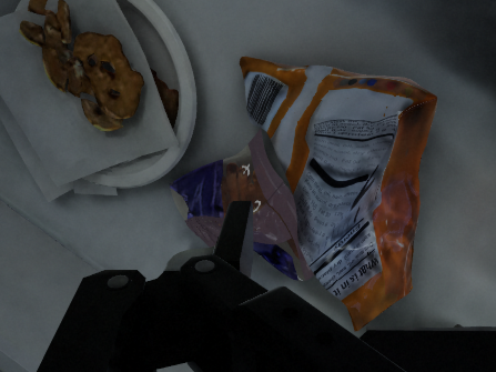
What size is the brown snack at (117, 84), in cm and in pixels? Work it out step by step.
True size ~ 5.9 cm
Edges: (91, 32), (133, 115)
Size in the image = sqrt((133 - 91)**2 + (115 - 32)**2) = 93 px
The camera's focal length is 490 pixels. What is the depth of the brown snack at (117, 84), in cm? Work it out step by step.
Depth = focal length * true size / size in the image = 490 * 5.9 / 93 = 31.1 cm
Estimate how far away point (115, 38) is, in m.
0.318
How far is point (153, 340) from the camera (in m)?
0.107
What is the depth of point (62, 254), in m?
0.419
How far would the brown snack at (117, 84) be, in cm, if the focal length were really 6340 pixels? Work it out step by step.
Depth = focal length * true size / size in the image = 6340 * 5.9 / 93 = 402.2 cm
